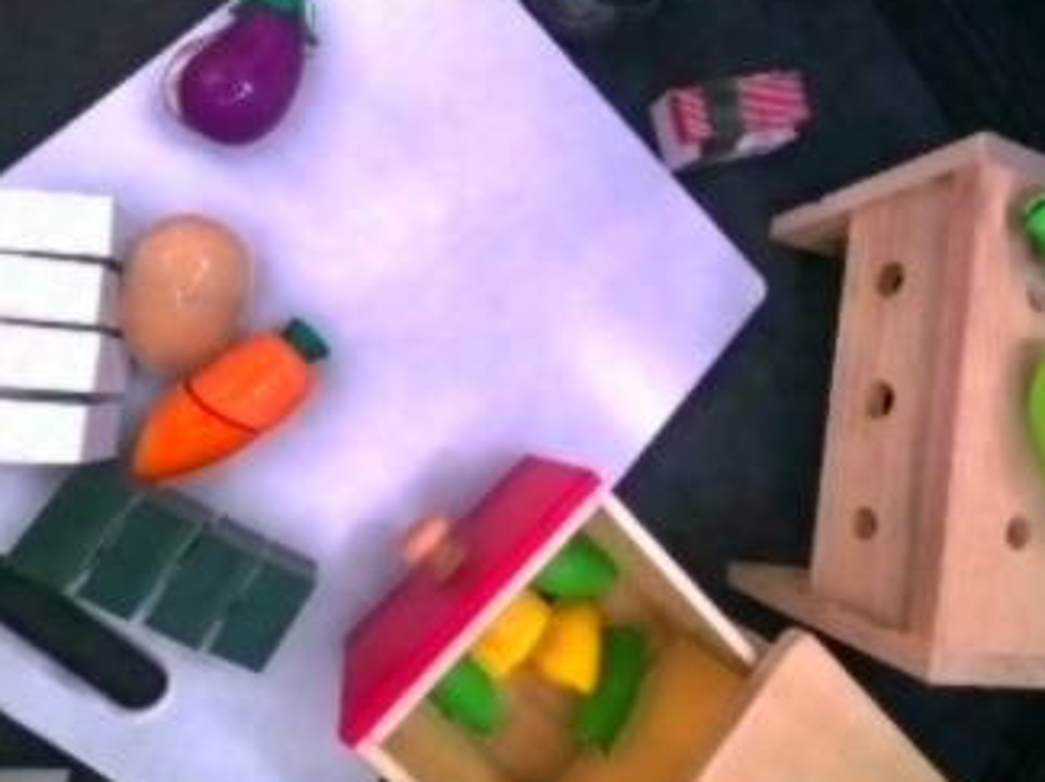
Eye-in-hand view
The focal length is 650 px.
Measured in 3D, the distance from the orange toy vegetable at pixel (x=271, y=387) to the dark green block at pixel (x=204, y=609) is 8.1 centimetres.
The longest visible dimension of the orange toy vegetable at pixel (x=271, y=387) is 4.5 centimetres.
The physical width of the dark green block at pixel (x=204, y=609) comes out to 2.3 centimetres.
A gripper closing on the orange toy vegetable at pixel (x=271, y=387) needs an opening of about 3.2 centimetres.
